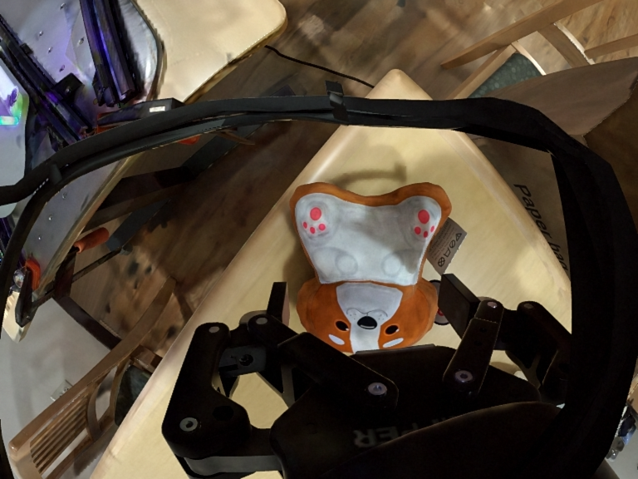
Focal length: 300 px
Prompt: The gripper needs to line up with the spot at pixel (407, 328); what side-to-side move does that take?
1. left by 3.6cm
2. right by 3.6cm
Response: 2.

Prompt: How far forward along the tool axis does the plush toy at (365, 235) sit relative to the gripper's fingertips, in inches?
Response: 0.3in

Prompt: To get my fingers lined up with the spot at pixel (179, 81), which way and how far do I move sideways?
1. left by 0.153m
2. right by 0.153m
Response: 1.

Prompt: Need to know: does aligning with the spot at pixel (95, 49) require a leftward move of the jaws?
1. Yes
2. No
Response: 1.

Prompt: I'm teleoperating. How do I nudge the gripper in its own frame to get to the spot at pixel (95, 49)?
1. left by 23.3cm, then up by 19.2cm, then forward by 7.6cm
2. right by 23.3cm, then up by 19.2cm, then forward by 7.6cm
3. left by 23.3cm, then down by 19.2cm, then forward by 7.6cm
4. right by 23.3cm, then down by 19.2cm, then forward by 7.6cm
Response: 1.

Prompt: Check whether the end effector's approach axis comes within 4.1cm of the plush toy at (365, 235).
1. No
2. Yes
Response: 2.

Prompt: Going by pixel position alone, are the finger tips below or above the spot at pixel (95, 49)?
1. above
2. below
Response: 2.

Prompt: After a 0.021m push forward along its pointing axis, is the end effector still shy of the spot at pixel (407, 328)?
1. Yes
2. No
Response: 2.

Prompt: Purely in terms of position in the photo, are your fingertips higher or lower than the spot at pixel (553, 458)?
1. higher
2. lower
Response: 1.

